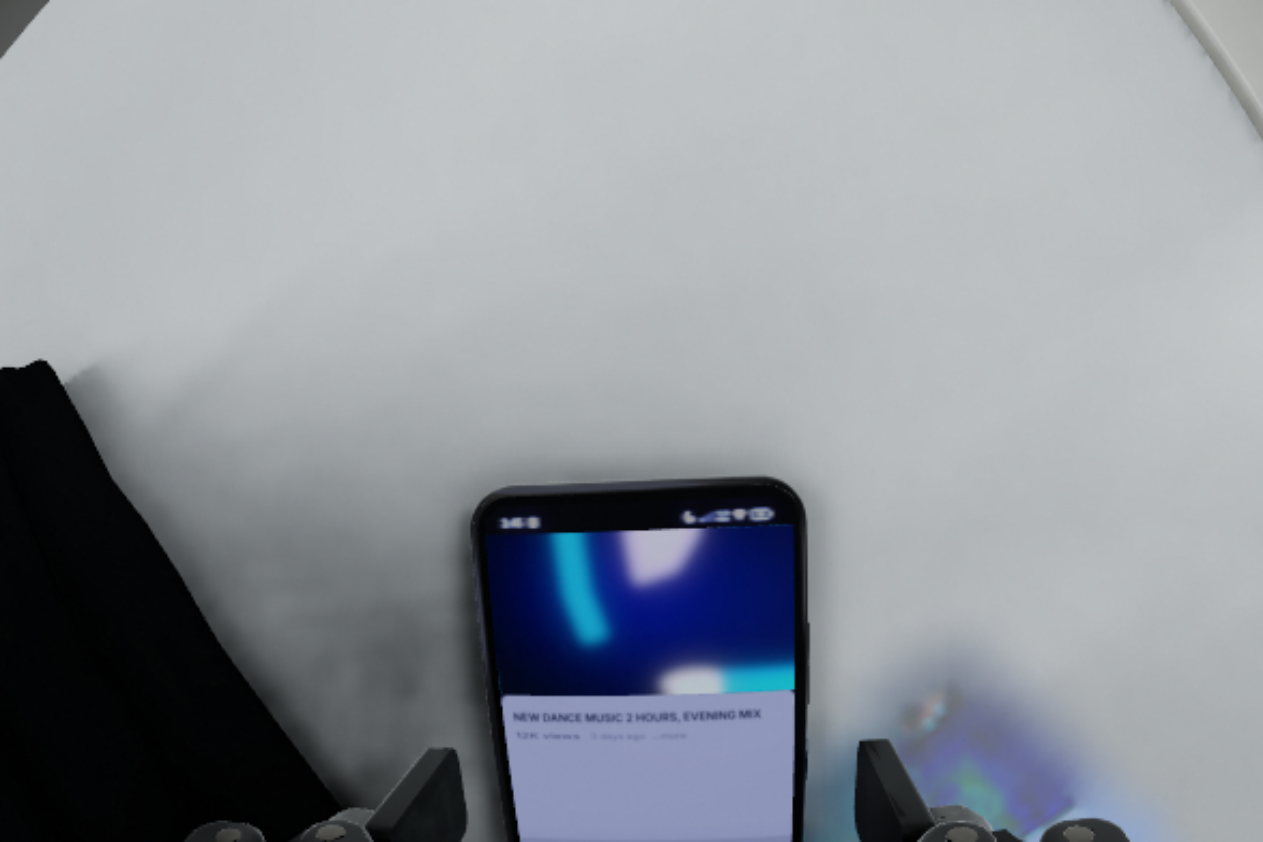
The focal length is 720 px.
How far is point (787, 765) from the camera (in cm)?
16.3
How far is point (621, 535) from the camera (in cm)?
16.0
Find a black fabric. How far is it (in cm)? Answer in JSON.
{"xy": [104, 531], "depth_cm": 15.1}
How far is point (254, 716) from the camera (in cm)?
16.3
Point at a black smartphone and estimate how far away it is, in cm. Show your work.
Location: (694, 789)
Endpoints: (489, 721), (807, 715)
Span in pixels = √((807 − 489)² + (721 − 715)²) = 318 px
Real span ≈ 7.6 cm
Depth = focal length × real span ÷ span in pixels = 720 × 7.6 ÷ 318 = 17.2 cm
